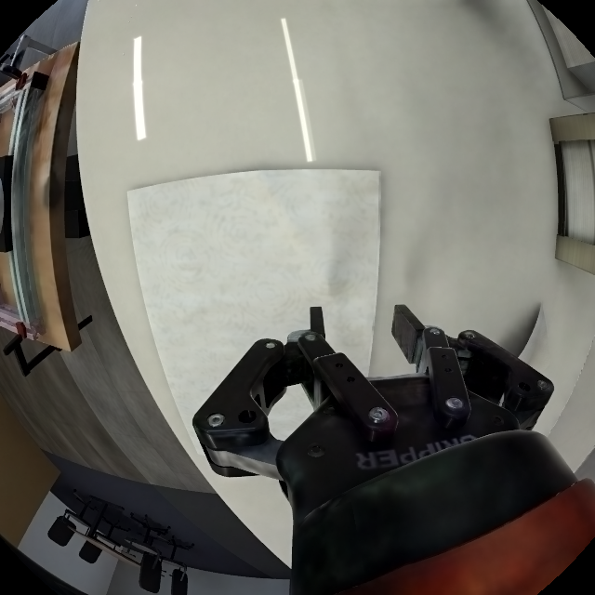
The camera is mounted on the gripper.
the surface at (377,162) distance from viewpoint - 6 in.
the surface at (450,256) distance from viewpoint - 7 in.
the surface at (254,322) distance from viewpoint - 8 in.
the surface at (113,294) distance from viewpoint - 8 in.
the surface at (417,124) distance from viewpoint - 6 in.
